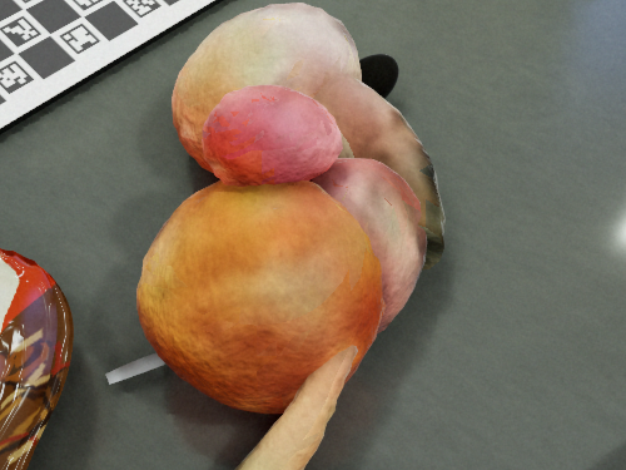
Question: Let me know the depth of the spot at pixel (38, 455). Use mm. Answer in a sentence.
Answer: The camera is separated from the spot at pixel (38, 455) by 298 millimeters.

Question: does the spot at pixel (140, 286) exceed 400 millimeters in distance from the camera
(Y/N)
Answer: N

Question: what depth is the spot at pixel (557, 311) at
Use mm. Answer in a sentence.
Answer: Relative to the camera, the spot at pixel (557, 311) sits at a depth of 331 millimeters.

